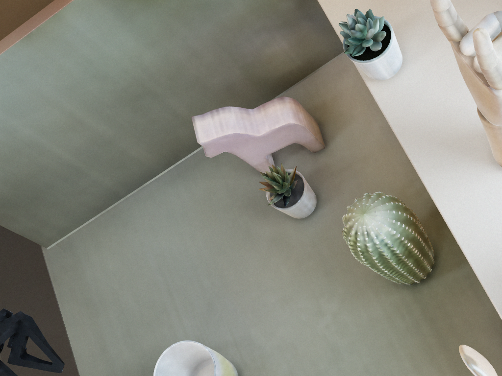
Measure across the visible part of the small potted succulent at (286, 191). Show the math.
True size ≈ 6.5 cm
Edge pixels: (268, 204), (305, 179)
Size in pixels = √((305 − 268)² + (204 − 179)²) = 45 px
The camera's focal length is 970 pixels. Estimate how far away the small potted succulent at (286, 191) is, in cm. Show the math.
Distance from the camera = focal length × true size ÷ size in pixels = 970 × 6.5 ÷ 45 = 140.1 cm
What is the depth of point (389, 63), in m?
1.143
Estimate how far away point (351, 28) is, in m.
1.113
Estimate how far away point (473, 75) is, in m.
0.902
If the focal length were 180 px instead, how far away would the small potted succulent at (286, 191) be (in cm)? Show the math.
Distance from the camera = focal length × true size ÷ size in pixels = 180 × 6.5 ÷ 45 = 26.0 cm
